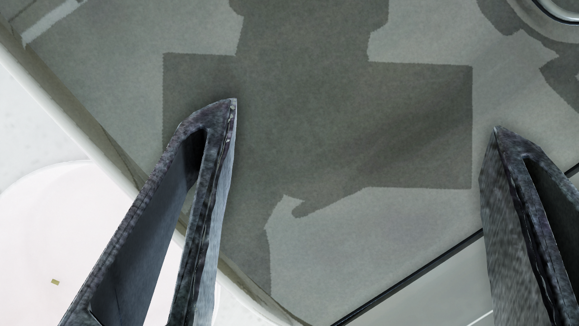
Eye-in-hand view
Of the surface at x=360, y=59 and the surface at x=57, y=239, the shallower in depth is the surface at x=360, y=59.
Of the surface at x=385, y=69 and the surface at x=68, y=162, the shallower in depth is the surface at x=385, y=69.
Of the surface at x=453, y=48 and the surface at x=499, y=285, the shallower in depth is the surface at x=499, y=285.
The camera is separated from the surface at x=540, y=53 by 0.13 meters.
